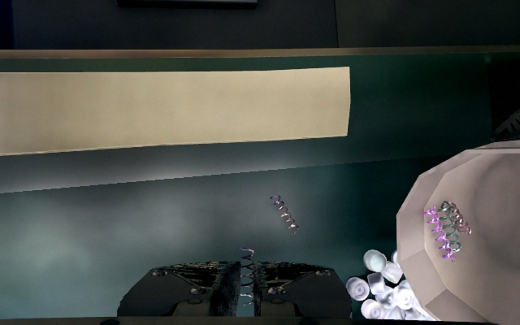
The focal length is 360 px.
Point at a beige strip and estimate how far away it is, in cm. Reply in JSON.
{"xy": [314, 106], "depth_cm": 21.7}
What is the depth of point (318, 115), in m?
0.217
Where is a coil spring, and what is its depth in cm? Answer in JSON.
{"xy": [451, 242], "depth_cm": 16.7}
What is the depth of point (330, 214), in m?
0.224
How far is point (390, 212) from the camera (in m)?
0.234
